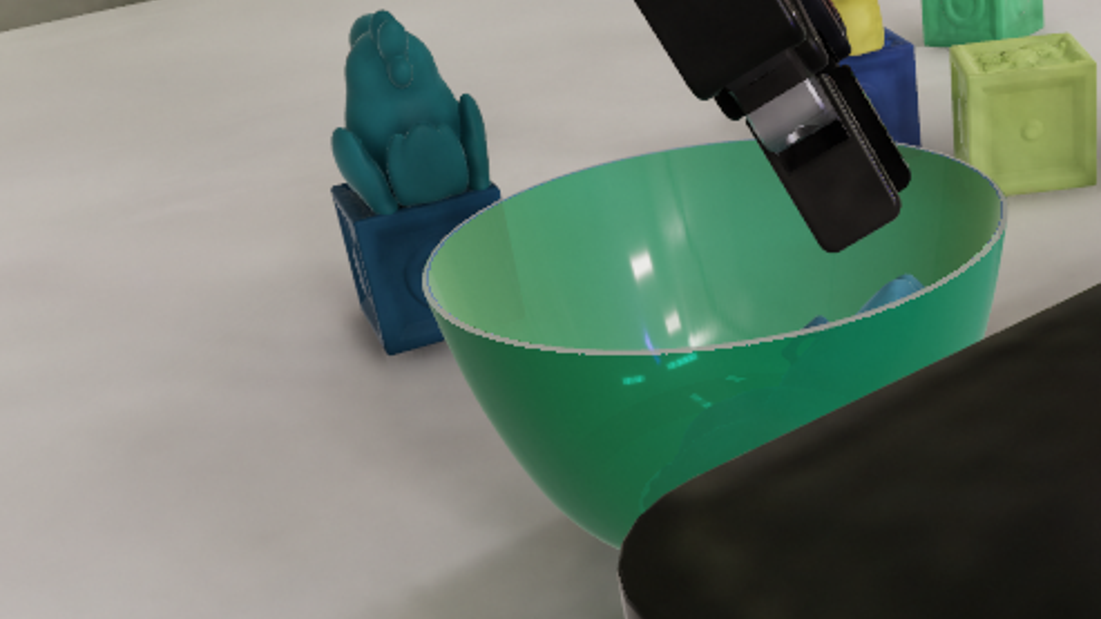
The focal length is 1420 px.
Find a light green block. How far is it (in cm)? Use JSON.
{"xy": [1012, 126], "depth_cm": 59.3}
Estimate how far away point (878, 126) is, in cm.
39.1
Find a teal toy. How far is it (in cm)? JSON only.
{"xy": [434, 153], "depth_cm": 50.1}
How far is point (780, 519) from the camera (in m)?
0.204
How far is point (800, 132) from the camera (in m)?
0.324
